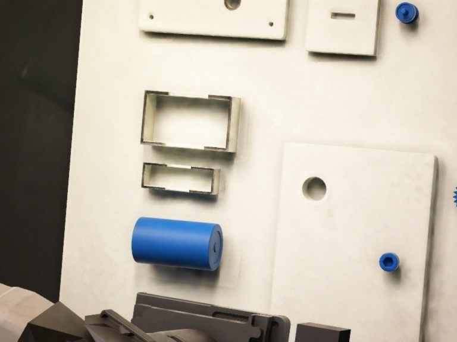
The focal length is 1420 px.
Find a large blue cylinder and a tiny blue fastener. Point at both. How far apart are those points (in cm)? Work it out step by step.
Large blue cylinder: at (155, 249), depth ≈ 99.8 cm
Tiny blue fastener: at (389, 263), depth ≈ 95.8 cm
Offset across the image ≈ 16.0 cm
Depth offset = 99.8 - 95.8 = 4.0 cm
Straight-line distance = sqrt(offset across the image^2 + depth offset^2) = sqrt(16.0^2 + 4.0^2) = 16.5 cm
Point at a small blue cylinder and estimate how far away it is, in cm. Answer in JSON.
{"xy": [409, 14], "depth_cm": 96.4}
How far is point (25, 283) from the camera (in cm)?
107.1
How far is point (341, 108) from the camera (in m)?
0.992
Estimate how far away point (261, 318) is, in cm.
84.5
